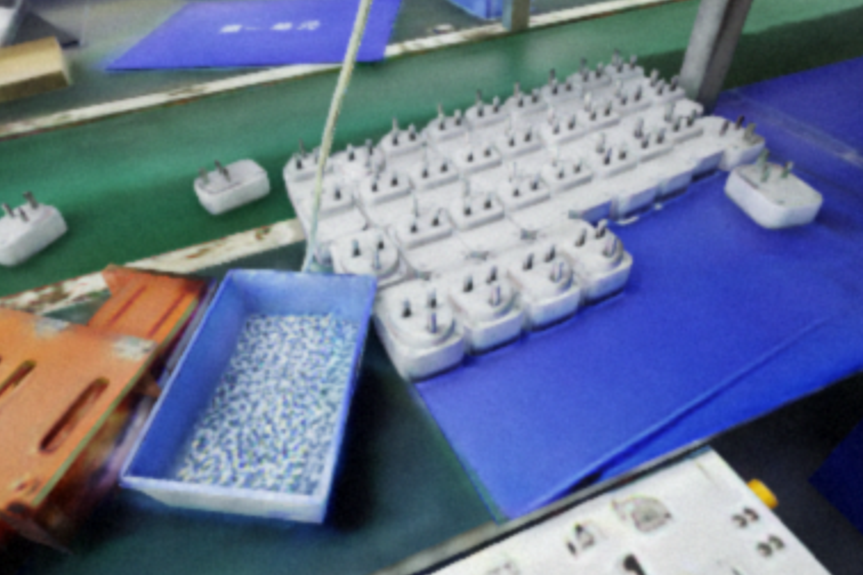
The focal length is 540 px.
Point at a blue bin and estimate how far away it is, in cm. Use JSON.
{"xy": [256, 288], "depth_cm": 47.0}
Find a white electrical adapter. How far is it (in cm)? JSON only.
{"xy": [706, 147], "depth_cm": 59.8}
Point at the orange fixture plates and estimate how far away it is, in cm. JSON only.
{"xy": [1, 441], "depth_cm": 34.0}
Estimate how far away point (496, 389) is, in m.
0.42
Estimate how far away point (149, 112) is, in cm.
87.2
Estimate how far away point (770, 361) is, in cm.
42.1
